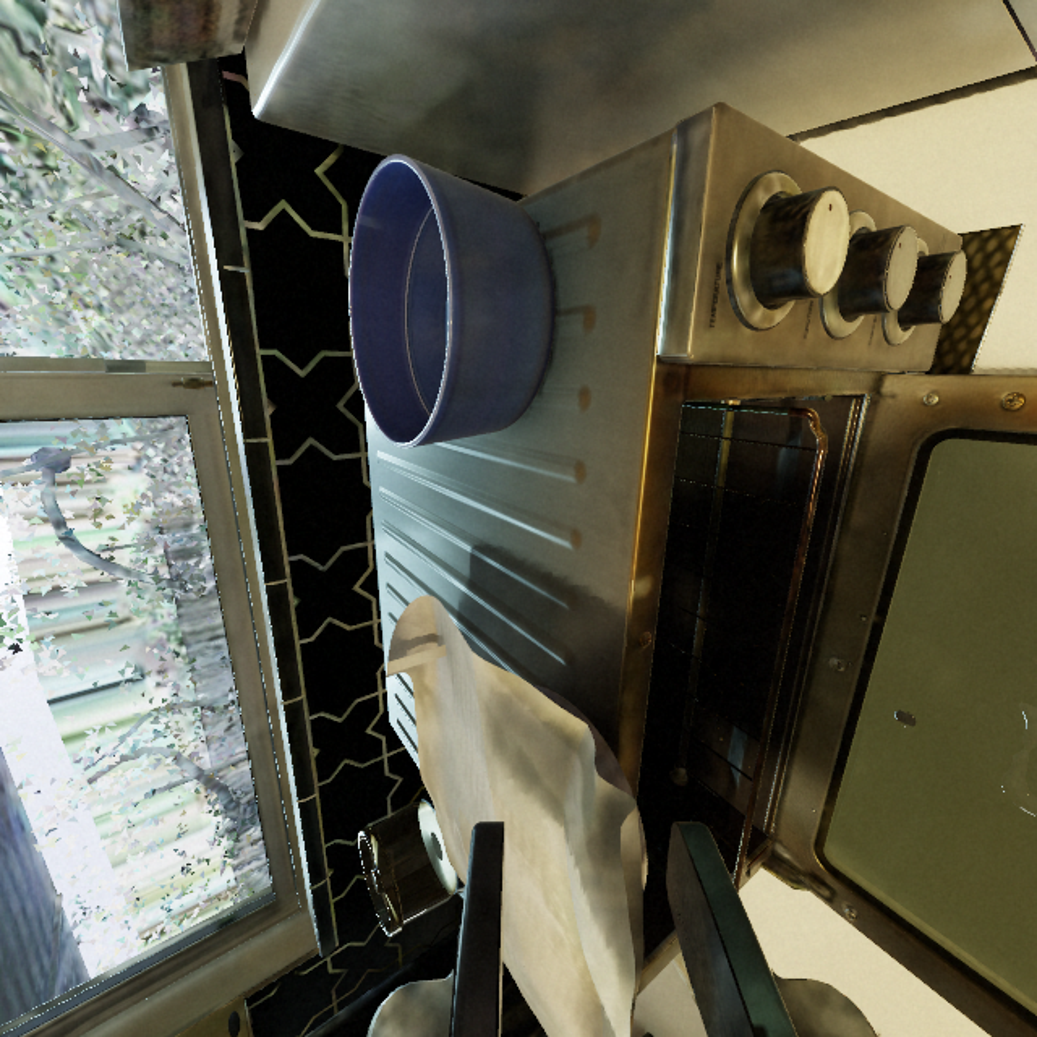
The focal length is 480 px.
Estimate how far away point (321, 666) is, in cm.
58.3
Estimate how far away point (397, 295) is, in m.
0.240
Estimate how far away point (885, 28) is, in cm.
20.7
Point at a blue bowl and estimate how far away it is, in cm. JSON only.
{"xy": [472, 355], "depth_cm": 16.6}
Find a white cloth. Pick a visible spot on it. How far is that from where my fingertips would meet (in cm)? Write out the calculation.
Where the fingertips would meet: pixel (588, 850), depth: about 10.6 cm
White cloth: pixel (456, 692), depth: about 19.7 cm
Forward = object depth - fingertip depth = 19.7 - 10.6 = 9.1 cm
Right of the fingertips: about -4.1 cm
Down from the fingertips: about -0.2 cm
Total distance = sqrt(forward^2 + right^2 + down^2) = sqrt(9.1^2 + (-4.1)^2 + (-0.2)^2) = 10.0 cm
